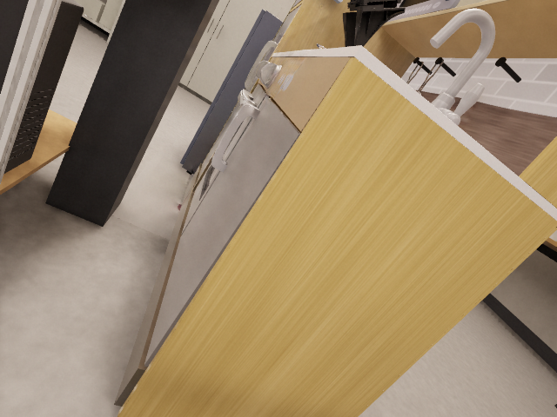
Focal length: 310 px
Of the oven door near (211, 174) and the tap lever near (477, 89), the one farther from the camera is the oven door.
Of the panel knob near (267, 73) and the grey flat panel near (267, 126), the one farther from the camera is the panel knob.
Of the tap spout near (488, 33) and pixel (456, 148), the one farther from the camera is the tap spout near (488, 33).
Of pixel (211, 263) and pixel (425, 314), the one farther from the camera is pixel (425, 314).
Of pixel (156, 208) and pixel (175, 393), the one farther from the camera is pixel (156, 208).
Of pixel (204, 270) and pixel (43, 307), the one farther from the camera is pixel (43, 307).
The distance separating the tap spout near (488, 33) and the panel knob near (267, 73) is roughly 40.3 centimeters.
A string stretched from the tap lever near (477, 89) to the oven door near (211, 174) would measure 74.6 centimeters.
